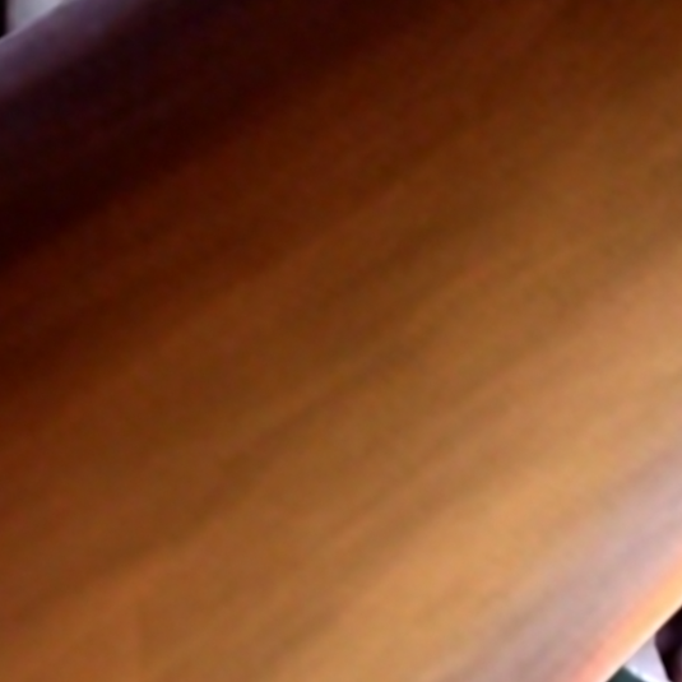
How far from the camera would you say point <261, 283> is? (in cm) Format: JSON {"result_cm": 4.0}
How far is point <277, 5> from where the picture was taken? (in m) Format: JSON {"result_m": 0.043}
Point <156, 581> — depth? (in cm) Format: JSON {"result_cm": 3.9}
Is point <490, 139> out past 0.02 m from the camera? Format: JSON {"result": true}
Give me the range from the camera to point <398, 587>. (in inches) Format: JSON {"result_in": 1.6}
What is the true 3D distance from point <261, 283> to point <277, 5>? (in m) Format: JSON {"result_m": 0.008}
